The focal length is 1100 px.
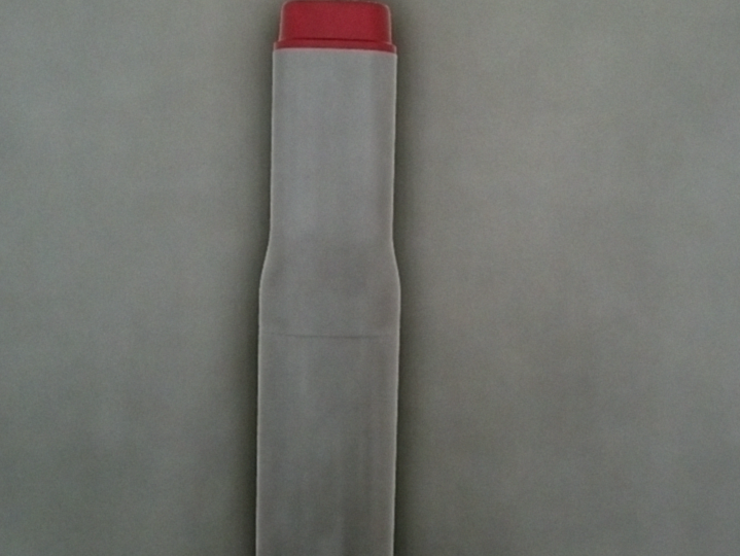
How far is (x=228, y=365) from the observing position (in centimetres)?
13.8

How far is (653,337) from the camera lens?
5.47 inches

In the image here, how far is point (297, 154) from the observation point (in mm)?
121

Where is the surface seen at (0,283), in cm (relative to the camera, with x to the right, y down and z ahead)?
(-4.6, 0.1, 13.7)

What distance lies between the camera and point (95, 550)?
0.459ft

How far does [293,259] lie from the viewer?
0.400 ft

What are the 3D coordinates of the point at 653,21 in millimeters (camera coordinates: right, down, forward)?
(35, -31, 135)

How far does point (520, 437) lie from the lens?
0.459 ft

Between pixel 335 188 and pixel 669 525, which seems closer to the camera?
pixel 335 188

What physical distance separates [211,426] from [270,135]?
0.122 feet

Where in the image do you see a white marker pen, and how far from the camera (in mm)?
(340, 465), 123 mm

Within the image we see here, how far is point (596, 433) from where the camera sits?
0.460 feet

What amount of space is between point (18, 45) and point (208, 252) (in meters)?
0.033

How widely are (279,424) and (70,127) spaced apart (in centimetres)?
4.5

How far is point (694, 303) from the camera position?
0.139m
